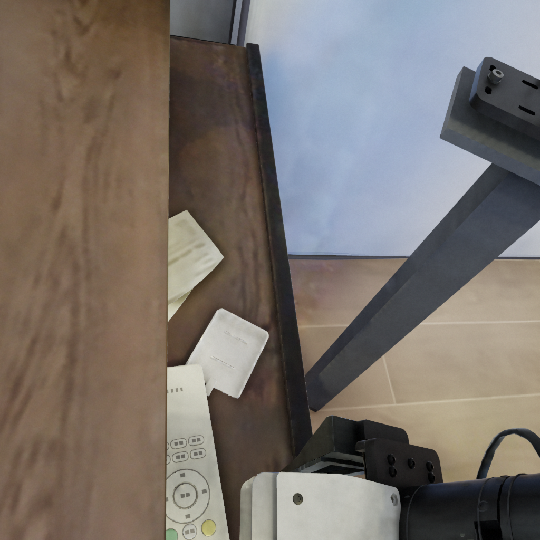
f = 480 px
Estimate how far from the lens the spot at <376, 270> is. Measure in cm. Answer in JSON. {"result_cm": 129.2}
Estimate how far from the lens the white battery cover at <233, 345> is. Measure in cm. Answer in JSON. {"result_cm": 40.8}
Estimate how far from the lens the spot at <253, 124> is. Measure in cm. Answer in JSON. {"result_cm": 55.8}
Estimate how far from the lens the spot at <76, 94> is. Measure in cm. Answer in JSON. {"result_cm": 35.1}
